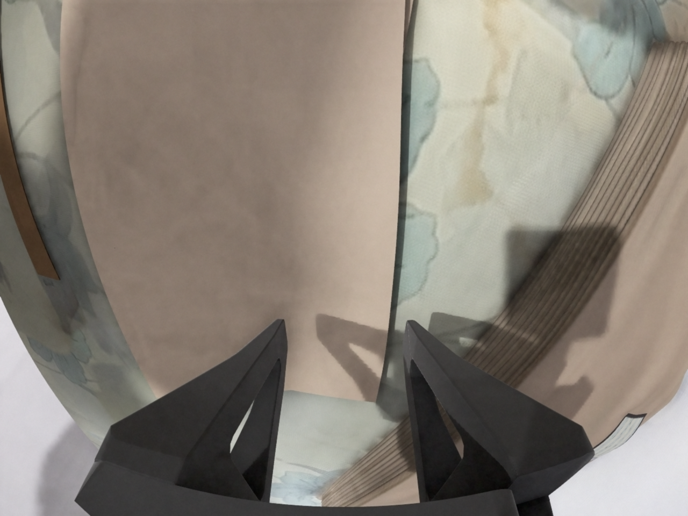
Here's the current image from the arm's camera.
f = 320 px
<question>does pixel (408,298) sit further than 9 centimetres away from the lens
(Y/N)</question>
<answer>Y</answer>
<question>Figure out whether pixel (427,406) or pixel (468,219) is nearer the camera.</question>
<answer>Pixel (427,406) is closest.</answer>
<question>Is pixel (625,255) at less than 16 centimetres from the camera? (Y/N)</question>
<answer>Y</answer>
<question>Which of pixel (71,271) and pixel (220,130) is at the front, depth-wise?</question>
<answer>Pixel (220,130) is nearer the lens.</answer>
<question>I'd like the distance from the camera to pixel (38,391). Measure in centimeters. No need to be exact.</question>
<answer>That's 31 centimetres.</answer>
